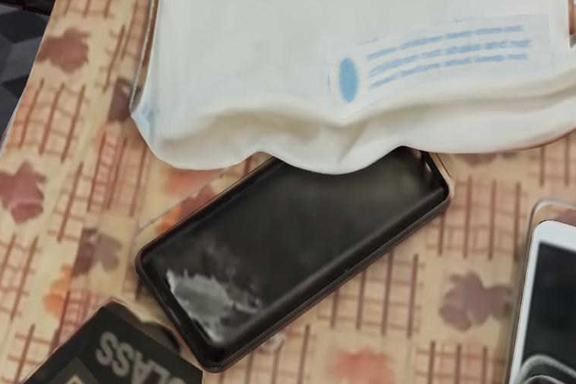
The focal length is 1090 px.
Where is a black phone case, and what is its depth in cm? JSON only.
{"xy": [239, 305], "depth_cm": 60.6}
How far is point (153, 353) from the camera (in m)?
0.596
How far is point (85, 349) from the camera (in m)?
0.600
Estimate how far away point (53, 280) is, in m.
0.621
